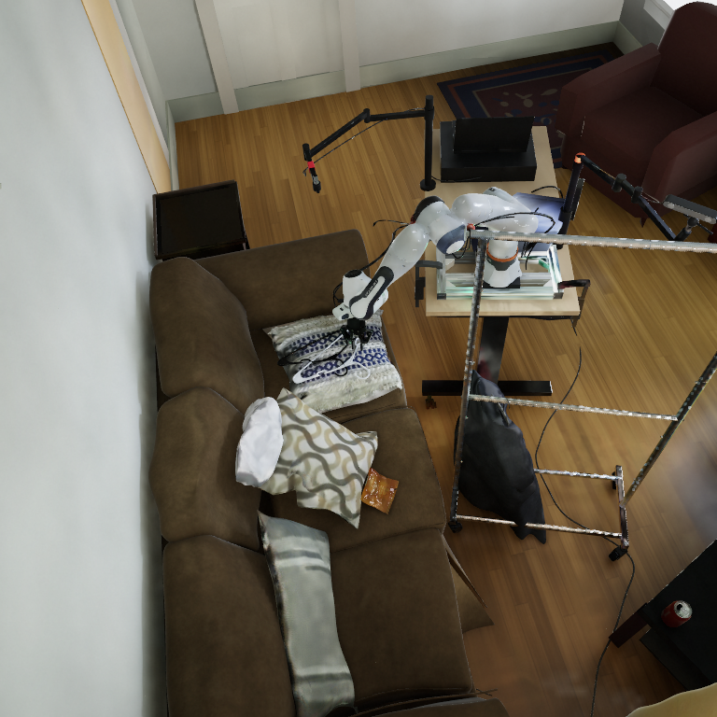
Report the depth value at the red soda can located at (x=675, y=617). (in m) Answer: Around 2.11 meters.
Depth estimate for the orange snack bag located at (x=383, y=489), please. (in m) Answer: It's roughly 2.50 meters from the lens.
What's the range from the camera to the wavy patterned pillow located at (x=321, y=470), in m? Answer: Looks like 2.36 meters.
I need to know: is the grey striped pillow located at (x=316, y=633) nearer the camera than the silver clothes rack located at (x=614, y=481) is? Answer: Yep
